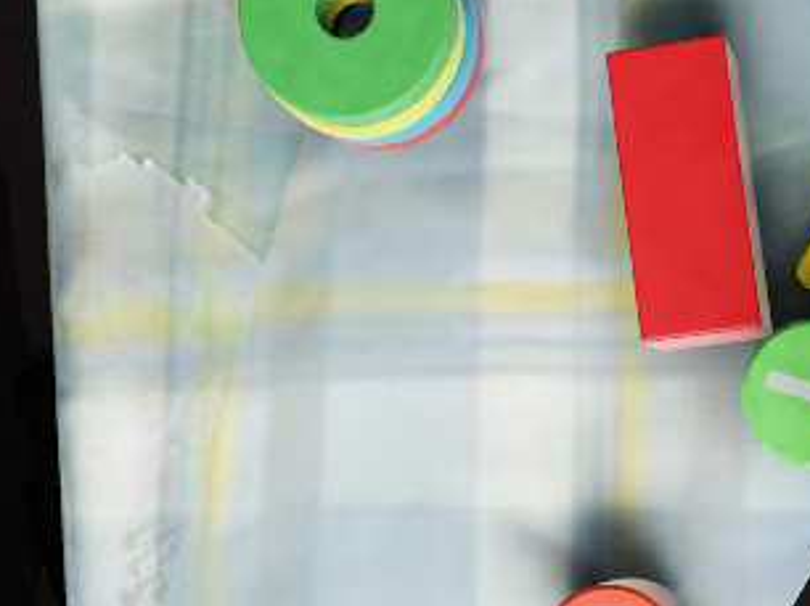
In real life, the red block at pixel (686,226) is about six centimetres long.
